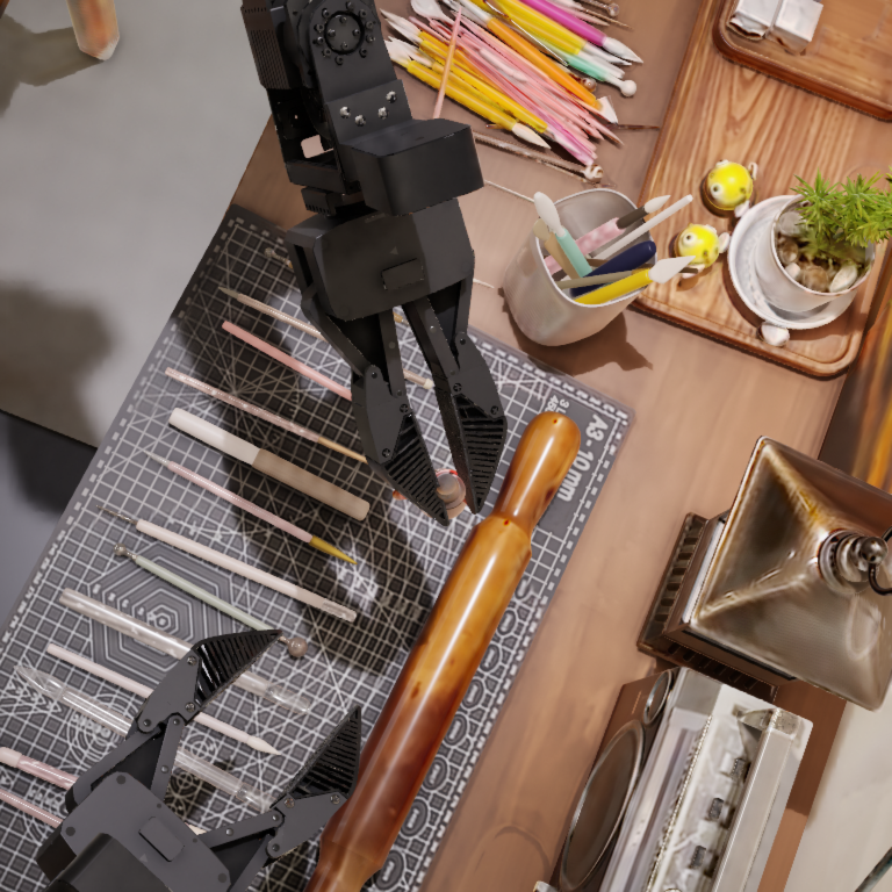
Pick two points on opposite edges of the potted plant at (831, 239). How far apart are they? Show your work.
Real span: about 7.3 cm
Edges: (778, 210), (874, 263)
Span in the image = sqrt((874 - 778)^2 + (263 - 210)^2) = 110 px
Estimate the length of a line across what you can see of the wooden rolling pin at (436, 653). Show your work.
Real span: about 4.1 cm
Edges: (414, 643), (474, 672)
Span in the image = sqrt((474 - 414)^2 + (672 - 643)^2) = 67 px
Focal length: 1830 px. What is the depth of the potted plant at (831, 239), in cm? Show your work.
Depth = focal length * real span / span in the image = 1830 * 7.3 / 110 = 121.4 cm
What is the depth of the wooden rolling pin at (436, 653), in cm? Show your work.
Depth = focal length * real span / span in the image = 1830 * 4.1 / 67 = 112.0 cm
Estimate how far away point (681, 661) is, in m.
1.180
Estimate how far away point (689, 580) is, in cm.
115.9
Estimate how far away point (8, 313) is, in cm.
191.2
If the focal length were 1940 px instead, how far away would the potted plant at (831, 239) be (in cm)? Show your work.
Depth = focal length * real span / span in the image = 1940 * 7.3 / 110 = 128.7 cm
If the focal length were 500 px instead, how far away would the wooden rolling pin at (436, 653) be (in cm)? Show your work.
Depth = focal length * real span / span in the image = 500 * 4.1 / 67 = 30.6 cm
